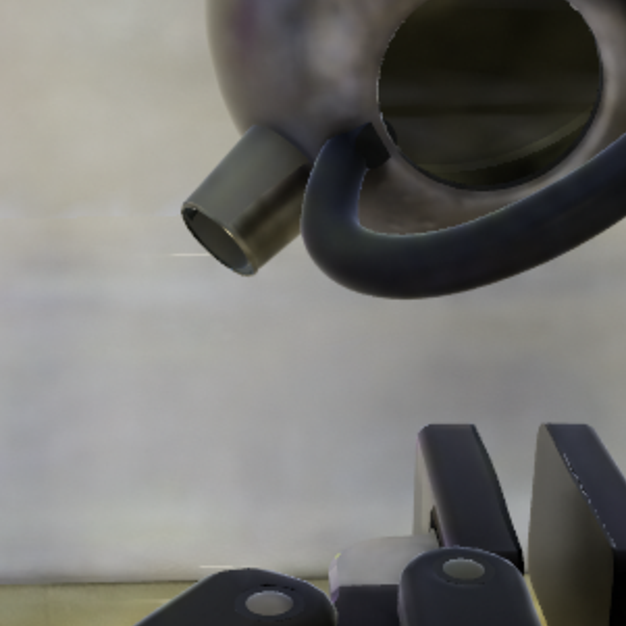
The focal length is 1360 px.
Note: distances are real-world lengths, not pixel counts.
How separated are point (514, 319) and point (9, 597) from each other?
24.3 cm

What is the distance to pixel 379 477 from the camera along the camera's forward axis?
52.8 cm

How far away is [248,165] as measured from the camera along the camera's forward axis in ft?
1.48

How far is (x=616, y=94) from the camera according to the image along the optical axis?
1.417ft

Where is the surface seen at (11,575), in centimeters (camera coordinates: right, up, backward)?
(-11.1, -9.7, -50.0)

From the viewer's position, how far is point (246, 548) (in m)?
0.50

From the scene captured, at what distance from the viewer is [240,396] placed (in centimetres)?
56.0

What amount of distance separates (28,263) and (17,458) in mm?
108

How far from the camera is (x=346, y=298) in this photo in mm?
603

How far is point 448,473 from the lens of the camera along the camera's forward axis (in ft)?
0.50

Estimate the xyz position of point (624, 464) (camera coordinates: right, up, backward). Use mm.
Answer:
(122, -59, -531)

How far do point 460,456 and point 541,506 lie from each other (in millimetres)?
17

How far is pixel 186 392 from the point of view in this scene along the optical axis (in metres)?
0.56

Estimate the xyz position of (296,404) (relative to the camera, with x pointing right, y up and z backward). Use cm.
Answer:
(-0.7, -3.8, -55.6)

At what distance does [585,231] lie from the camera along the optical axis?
13.33 inches

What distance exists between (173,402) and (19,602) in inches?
4.09
